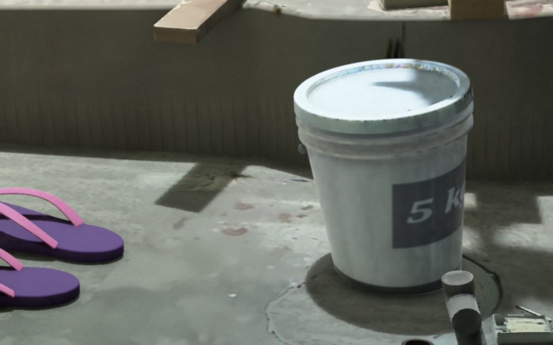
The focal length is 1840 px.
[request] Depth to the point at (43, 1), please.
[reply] 2.06 metres
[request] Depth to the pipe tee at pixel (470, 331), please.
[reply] 1.64 metres
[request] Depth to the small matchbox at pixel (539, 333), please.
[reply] 1.72 metres
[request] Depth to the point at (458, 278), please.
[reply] 1.67 metres
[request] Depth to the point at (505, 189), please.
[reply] 2.05 metres
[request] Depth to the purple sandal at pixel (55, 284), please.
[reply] 1.78 metres
